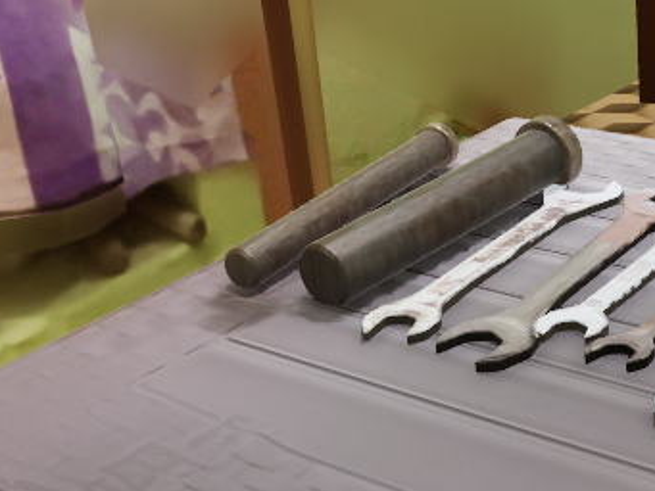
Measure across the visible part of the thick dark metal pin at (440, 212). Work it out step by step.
Real size ≈ 2.9 cm
Endpoints: (425, 184), (455, 239)
Size in pixels = √((455 - 425)² + (239 - 184)²) = 63 px
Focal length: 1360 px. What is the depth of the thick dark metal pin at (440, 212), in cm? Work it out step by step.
Distance = focal length · real size / size in pixels = 1360 · 2.9 / 63 = 62.6 cm
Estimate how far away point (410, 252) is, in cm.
61.6
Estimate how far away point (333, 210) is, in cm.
66.4
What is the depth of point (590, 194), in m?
0.691
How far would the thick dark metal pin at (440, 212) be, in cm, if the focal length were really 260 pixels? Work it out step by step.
Distance = focal length · real size / size in pixels = 260 · 2.9 / 63 = 12.0 cm
